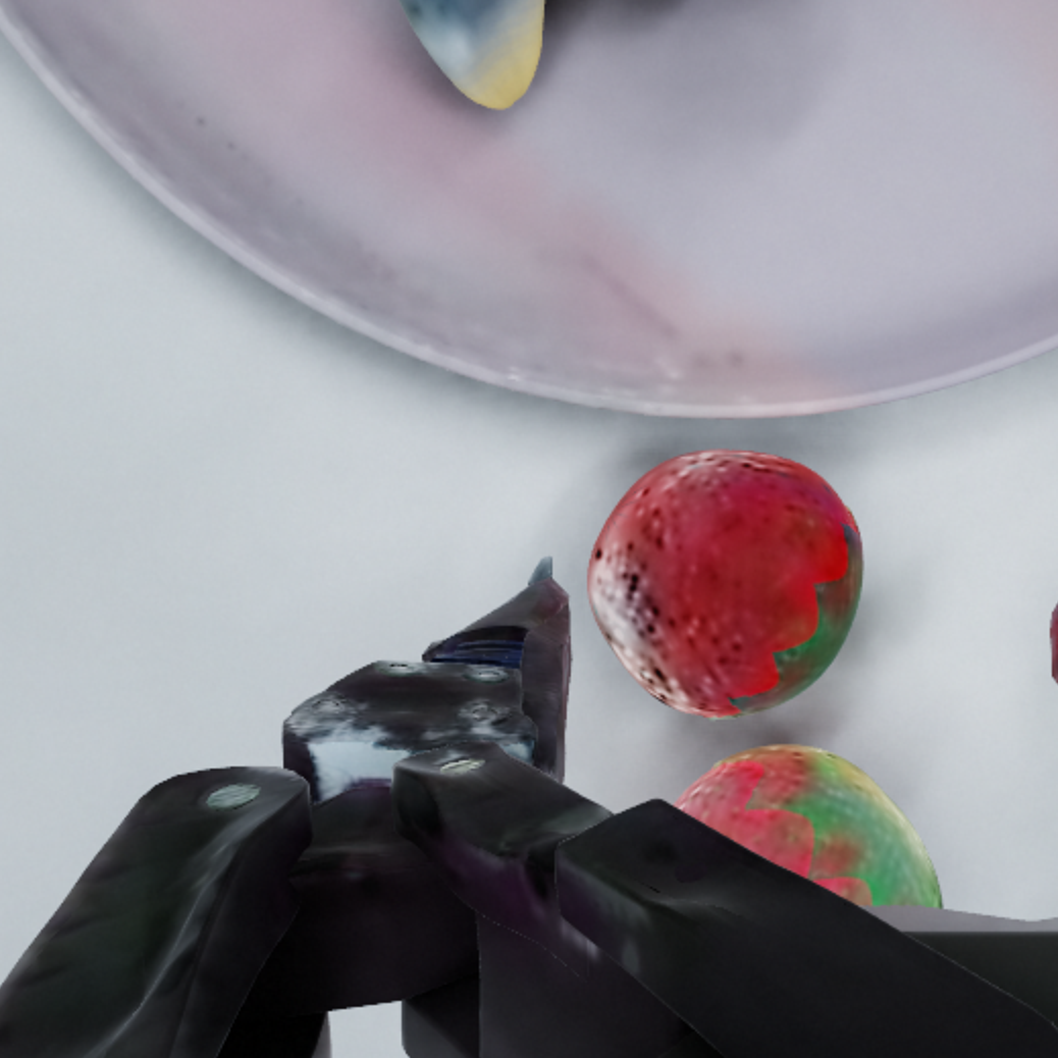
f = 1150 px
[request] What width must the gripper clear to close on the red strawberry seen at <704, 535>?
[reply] Approx. 0.046 m
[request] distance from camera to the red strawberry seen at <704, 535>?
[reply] Approx. 0.181 m
